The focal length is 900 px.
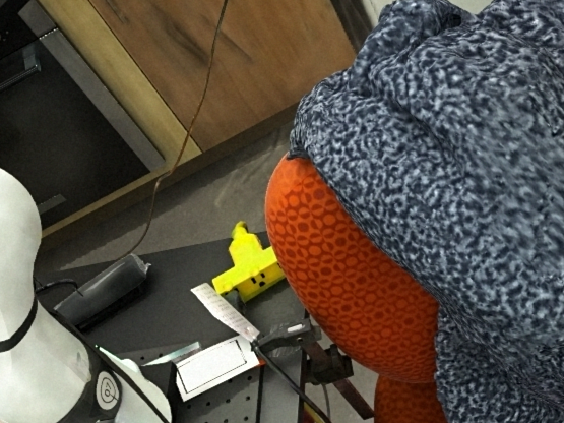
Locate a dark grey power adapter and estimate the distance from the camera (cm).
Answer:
(119,276), 118.8 cm

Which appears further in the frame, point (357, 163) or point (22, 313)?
point (357, 163)

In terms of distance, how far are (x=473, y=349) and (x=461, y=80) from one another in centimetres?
37.1

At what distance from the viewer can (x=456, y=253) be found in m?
0.815

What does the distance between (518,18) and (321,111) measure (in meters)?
0.209

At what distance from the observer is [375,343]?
106.5cm

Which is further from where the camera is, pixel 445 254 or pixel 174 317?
pixel 174 317

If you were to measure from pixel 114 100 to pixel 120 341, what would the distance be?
3.348 feet

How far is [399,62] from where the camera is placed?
2.805 ft

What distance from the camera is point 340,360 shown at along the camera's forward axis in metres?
1.098

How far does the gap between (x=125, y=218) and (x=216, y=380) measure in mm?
1480

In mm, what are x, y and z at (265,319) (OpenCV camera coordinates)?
(-19, 133, 1105)

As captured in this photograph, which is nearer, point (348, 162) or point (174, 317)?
point (348, 162)

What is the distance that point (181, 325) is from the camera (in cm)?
115.4

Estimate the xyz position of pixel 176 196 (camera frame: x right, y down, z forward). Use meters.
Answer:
(-0.279, -0.038, 2.433)

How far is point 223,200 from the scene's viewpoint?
2351 millimetres

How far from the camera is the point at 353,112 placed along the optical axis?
2.863 ft

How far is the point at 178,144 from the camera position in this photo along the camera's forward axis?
226.7 centimetres
